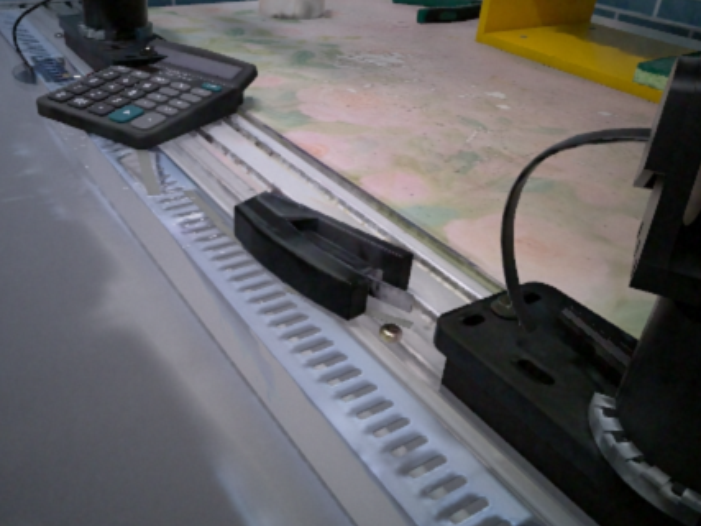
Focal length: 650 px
distance camera the black stapler at (291, 250)
I need it in centimetres.

32.4 cm

Compare the dark grey calculator at (153, 101) with pixel (665, 53): which one is closer to the camera?

The dark grey calculator at (153, 101)

Give me the range from the camera to pixel (659, 416). I need it in centimetres.

20.2 cm

Check whether pixel (623, 493) lies at a greater depth than pixel (23, 51). Answer yes or no.

No

Give me the range from the camera to pixel (84, 99). I need it in centimetres.

49.5 cm

Let me know the depth of pixel (417, 89). I need it in centimetres.

64.3 cm

Distance, the black stapler at (291, 250) to the dark grey calculator at (153, 101)? I need it in centimetres.

25.2 cm

Not the pixel distance, the real one: how far is pixel (659, 416) from pixel (600, 454)? I need it in centimetres.

2.7 cm

